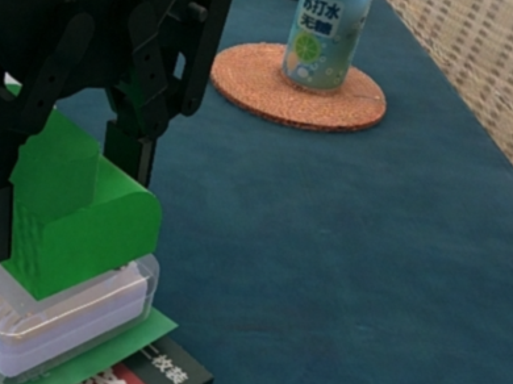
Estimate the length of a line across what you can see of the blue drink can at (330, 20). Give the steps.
Physical span ≈ 5.6 cm
Edge pixels: (297, 10), (361, 31)
Span in the image = √((361 - 297)² + (31 - 10)²) = 67 px
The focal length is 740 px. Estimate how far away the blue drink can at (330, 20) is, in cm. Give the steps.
Distance = focal length · physical span / span in the image = 740 · 5.6 / 67 = 61.9 cm
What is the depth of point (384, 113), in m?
0.644
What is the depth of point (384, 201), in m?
0.532
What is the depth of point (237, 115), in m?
0.599
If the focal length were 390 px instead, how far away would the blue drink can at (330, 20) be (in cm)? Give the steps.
Distance = focal length · physical span / span in the image = 390 · 5.6 / 67 = 32.6 cm
